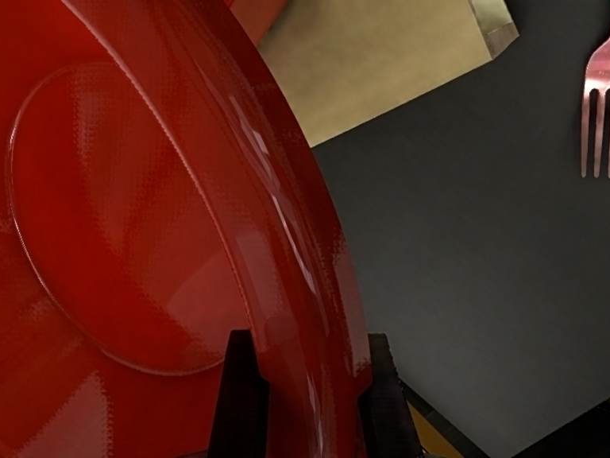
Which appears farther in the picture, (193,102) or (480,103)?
(480,103)

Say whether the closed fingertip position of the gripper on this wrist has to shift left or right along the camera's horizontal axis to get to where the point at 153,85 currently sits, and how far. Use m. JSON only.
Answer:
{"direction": "left", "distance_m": 0.020}

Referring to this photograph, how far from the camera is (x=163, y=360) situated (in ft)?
0.542

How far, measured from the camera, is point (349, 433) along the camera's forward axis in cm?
7.6

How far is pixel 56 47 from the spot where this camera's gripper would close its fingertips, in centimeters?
10.2

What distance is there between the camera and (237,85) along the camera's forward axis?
6.5 cm

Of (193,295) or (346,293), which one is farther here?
(193,295)

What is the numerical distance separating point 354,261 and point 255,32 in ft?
0.725

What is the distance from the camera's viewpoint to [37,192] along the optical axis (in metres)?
0.164

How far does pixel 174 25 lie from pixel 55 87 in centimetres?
9.8

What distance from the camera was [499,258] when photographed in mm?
338

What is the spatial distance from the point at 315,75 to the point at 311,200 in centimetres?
13.6

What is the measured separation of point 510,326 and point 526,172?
102 millimetres

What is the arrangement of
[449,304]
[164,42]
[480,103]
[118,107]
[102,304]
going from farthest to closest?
1. [449,304]
2. [480,103]
3. [102,304]
4. [118,107]
5. [164,42]

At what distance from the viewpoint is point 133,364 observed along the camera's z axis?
0.171m

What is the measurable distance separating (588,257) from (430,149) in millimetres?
109

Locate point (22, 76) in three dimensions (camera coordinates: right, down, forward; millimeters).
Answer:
(-76, -41, 144)

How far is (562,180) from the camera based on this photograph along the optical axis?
0.308 meters

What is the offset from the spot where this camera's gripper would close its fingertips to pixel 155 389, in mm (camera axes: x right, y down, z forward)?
(-46, 23, 69)

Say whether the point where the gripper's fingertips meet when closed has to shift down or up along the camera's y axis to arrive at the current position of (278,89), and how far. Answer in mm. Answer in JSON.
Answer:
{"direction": "up", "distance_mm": 43}

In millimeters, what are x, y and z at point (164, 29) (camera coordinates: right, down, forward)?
(-17, -24, 65)

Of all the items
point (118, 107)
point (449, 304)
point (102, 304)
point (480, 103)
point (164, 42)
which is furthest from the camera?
point (449, 304)

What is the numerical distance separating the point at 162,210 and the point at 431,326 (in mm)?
271

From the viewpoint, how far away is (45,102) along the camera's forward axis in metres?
0.149

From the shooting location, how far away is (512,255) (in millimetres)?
334

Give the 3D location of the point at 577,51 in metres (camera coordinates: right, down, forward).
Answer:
(0.139, -0.091, 0.283)

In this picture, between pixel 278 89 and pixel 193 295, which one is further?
pixel 193 295
